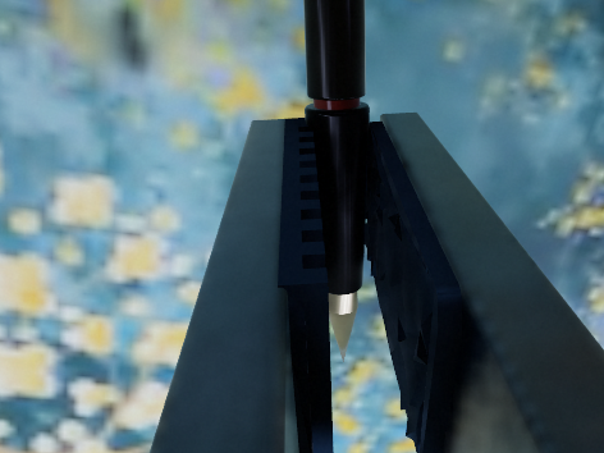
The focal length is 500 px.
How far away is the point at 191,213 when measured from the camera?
0.14m

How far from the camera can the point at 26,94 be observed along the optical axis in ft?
0.42

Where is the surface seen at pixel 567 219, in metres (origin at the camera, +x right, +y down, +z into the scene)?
(0.085, -0.002, 0.155)

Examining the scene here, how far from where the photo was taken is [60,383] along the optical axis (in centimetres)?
16.4

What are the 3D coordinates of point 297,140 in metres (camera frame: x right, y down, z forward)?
(-0.001, -0.012, 0.066)

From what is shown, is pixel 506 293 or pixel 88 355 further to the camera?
pixel 88 355

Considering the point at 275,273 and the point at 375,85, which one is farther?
the point at 375,85

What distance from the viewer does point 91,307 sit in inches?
6.06

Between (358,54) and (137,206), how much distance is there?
9.5 cm

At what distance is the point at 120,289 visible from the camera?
0.15 metres

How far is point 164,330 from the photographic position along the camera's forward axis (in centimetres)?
15.9

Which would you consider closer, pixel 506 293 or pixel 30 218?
pixel 506 293

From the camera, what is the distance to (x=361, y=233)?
77mm

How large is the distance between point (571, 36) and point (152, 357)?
0.16 meters

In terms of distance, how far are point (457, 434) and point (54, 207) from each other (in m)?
0.13

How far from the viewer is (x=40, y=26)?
12.2 centimetres

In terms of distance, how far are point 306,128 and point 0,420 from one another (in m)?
0.16
